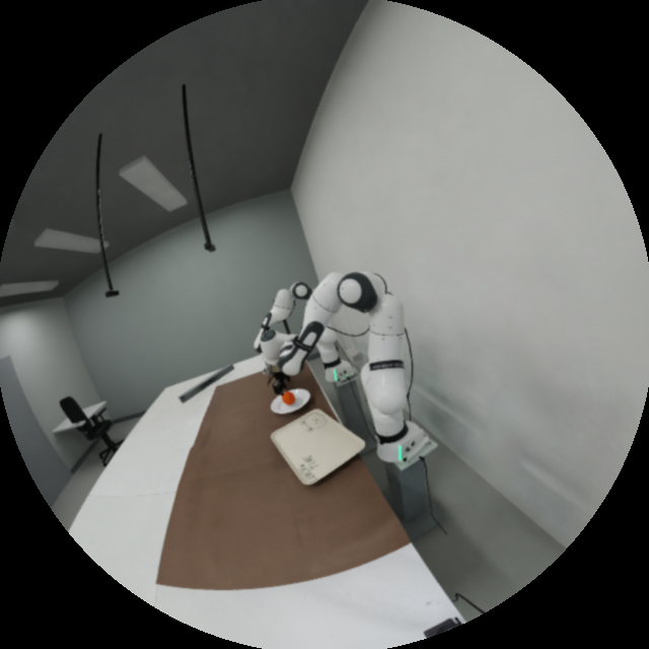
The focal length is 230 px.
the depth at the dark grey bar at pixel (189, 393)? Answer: The camera is 1.59 metres from the dark grey bar at pixel (189, 393).
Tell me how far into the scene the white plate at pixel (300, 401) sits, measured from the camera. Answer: 1.18 metres or so.
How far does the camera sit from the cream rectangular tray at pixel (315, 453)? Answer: I'd say 0.75 metres.
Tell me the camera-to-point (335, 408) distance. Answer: Roughly 2.27 metres.
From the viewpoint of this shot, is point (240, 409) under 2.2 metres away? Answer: yes
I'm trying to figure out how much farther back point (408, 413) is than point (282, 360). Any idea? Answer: I'd say 1.03 metres.
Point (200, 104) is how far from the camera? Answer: Around 0.84 metres.
